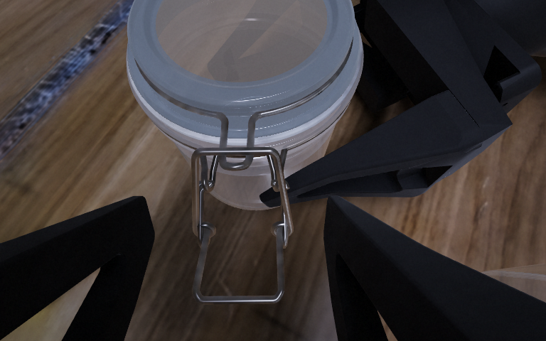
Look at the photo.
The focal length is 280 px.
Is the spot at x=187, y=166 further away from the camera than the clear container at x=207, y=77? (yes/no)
Yes.
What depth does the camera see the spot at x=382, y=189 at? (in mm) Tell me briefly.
The spot at x=382, y=189 has a depth from the camera of 135 mm.
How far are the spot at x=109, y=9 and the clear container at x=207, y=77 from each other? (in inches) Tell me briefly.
The distance of the spot at x=109, y=9 from the clear container at x=207, y=77 is about 7.9 in.
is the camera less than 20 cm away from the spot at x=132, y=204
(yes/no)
Yes.
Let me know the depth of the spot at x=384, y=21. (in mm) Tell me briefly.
In this image, the depth of the spot at x=384, y=21 is roughly 110 mm.
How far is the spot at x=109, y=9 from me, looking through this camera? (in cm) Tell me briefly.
The distance from the camera to the spot at x=109, y=9 is 21.7 cm.
